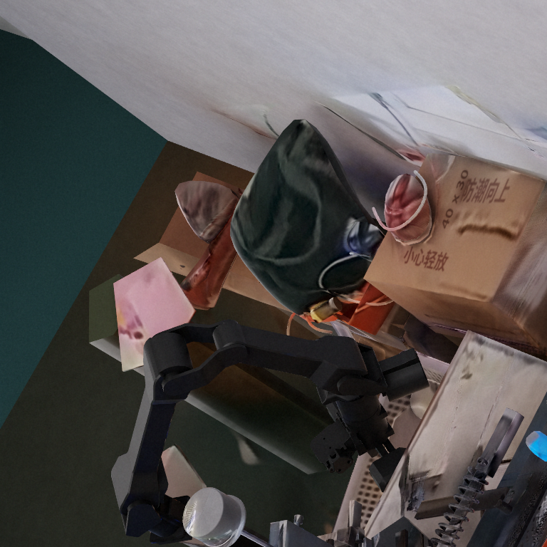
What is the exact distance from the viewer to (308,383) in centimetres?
363.0

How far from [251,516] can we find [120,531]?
1.110ft

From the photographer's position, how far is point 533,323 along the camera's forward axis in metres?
2.703

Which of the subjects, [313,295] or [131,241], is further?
[131,241]

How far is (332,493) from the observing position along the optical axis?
3474mm

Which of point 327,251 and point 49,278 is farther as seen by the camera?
point 49,278

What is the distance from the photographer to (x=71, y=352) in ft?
13.454

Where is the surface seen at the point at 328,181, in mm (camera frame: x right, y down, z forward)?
(86, -143, 2902)

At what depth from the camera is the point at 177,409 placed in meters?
3.821

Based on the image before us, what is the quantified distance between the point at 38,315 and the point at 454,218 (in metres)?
1.702

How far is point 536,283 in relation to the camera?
268.8 centimetres

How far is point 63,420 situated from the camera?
402.1 cm

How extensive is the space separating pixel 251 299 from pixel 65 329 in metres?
0.529

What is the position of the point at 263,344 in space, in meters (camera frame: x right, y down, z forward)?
(-0.014, 0.093, 2.464)

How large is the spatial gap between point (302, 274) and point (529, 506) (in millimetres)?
692

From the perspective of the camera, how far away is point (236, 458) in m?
3.662

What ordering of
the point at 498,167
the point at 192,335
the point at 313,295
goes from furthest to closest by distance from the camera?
the point at 313,295, the point at 498,167, the point at 192,335
